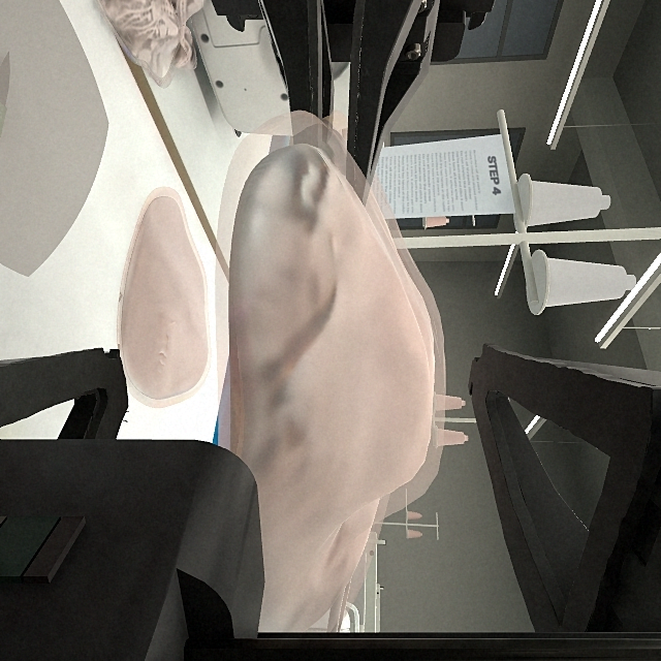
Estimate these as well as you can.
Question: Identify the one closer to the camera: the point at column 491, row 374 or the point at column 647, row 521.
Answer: The point at column 647, row 521

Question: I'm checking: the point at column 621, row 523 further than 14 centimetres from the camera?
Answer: No

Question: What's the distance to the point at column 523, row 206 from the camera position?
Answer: 73.5 centimetres

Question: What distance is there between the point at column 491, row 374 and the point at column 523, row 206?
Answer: 70.5 centimetres

